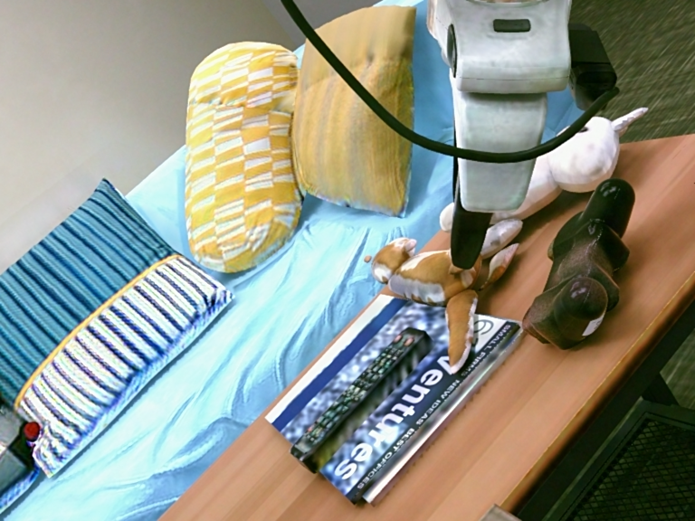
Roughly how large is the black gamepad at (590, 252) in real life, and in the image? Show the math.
True size ≈ 15.2 cm
Edge pixels: (557, 347), (617, 178)
Size in the image = √((617 - 557)² + (347 - 178)²) = 179 px
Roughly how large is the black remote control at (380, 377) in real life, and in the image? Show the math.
True size ≈ 16.7 cm
Edge pixels: (300, 463), (424, 331)
Size in the image = √((424 - 300)² + (463 - 331)²) = 181 px
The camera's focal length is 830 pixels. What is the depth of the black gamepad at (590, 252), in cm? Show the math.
Distance from the camera = focal length · true size / size in the image = 830 · 15.2 / 179 = 70.5 cm
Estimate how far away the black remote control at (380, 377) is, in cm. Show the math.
Distance from the camera = focal length · true size / size in the image = 830 · 16.7 / 181 = 76.6 cm
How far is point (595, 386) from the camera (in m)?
0.597
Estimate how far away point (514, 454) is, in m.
0.597
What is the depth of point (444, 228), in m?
0.950
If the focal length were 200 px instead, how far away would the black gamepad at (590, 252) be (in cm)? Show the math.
Distance from the camera = focal length · true size / size in the image = 200 · 15.2 / 179 = 17.0 cm
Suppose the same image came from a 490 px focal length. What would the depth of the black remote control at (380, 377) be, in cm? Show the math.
Distance from the camera = focal length · true size / size in the image = 490 · 16.7 / 181 = 45.2 cm
